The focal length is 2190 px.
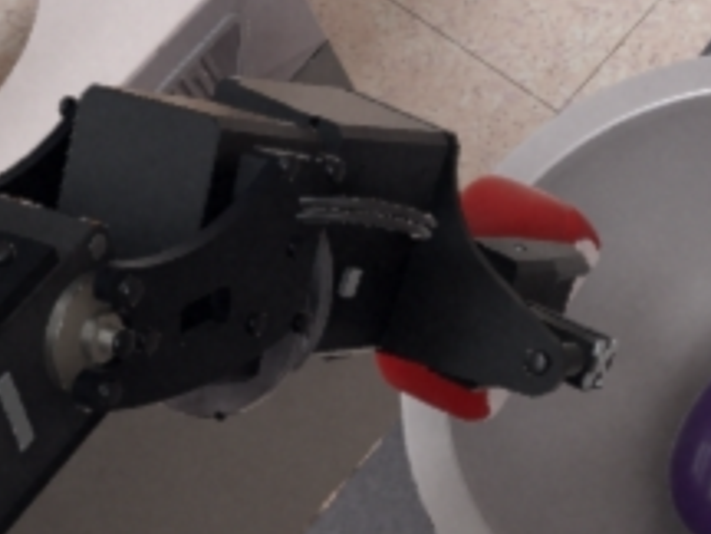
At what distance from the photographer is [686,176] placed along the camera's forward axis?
573 millimetres

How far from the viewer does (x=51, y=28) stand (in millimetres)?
883

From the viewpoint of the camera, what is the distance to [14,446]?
33.3cm

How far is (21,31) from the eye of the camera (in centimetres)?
146.9

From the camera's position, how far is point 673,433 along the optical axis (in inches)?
22.98

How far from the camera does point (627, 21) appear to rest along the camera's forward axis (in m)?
1.348

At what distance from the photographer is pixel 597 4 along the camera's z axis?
4.460 feet

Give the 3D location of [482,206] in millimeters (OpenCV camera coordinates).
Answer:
(28, -14, 487)

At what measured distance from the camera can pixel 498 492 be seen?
54.4cm

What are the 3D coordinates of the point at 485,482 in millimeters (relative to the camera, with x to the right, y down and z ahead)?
(32, 53, 540)

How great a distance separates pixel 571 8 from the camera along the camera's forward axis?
136.4cm
